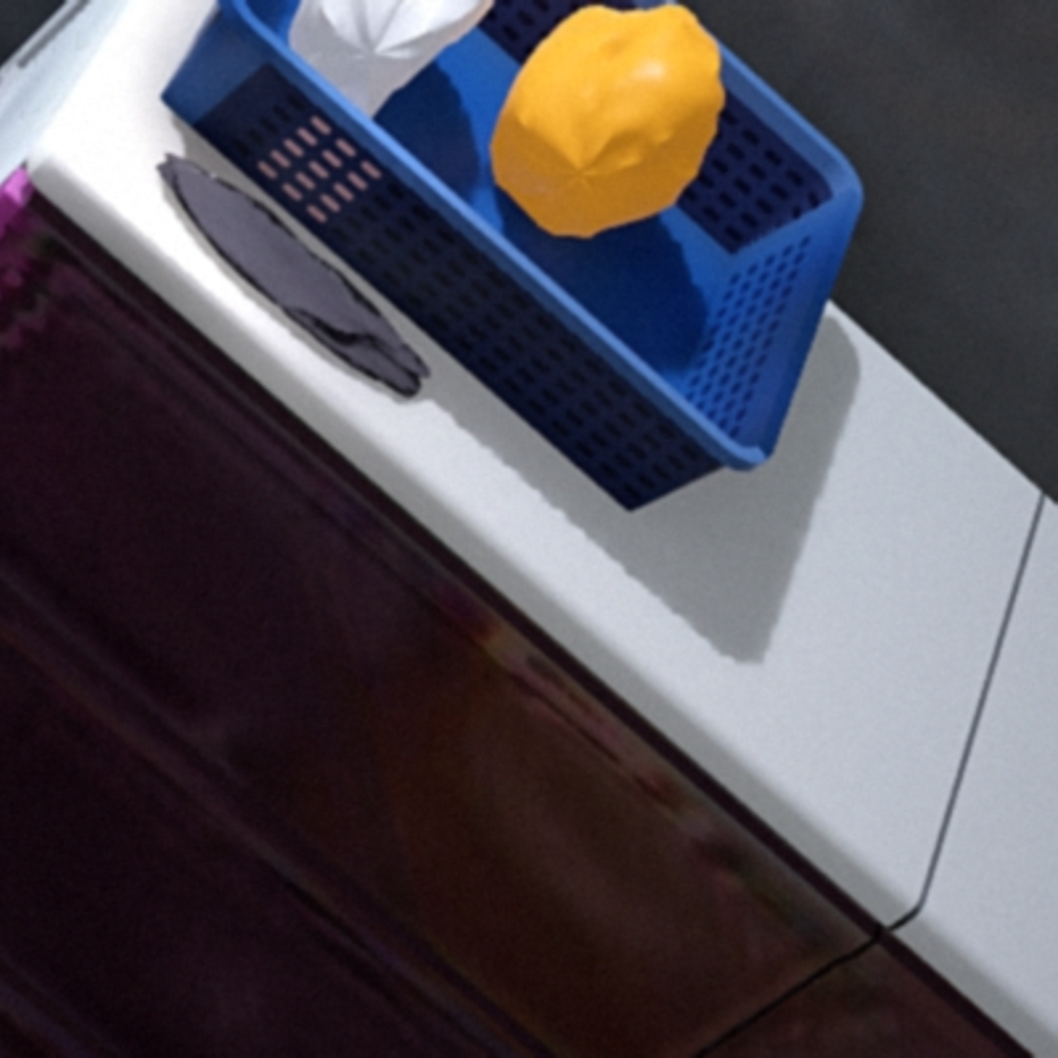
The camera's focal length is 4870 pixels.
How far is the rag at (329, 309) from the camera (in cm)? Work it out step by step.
Actual span ≈ 17.5 cm
Edge pixels: (163, 161), (420, 389)
Span in the image = √((420 − 163)² + (389 − 161)²) = 344 px
Depth = focal length × actual span ÷ span in the image = 4870 × 17.5 ÷ 344 = 247.7 cm
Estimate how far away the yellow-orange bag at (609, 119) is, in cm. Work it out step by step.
Actual span ≈ 13.7 cm
Edge pixels: (521, 208), (700, 29)
Span in the image = √((700 − 521)² + (208 − 29)²) = 253 px
Depth = focal length × actual span ÷ span in the image = 4870 × 13.7 ÷ 253 = 263.7 cm
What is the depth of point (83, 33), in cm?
266.9
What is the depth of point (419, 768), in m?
2.56
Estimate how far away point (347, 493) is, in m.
2.46
